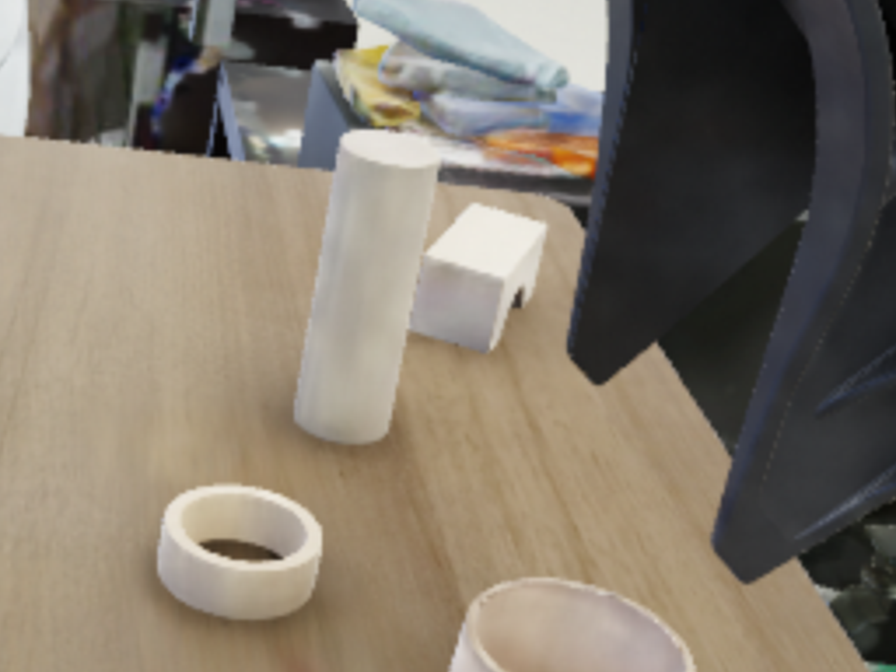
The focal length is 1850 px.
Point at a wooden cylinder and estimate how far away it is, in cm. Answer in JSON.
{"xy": [372, 271], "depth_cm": 52.8}
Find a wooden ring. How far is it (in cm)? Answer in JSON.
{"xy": [229, 509], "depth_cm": 48.6}
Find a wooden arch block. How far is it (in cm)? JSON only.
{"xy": [484, 239], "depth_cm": 64.5}
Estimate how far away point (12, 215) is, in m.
0.668
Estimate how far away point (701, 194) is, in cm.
38.6
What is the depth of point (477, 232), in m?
0.650
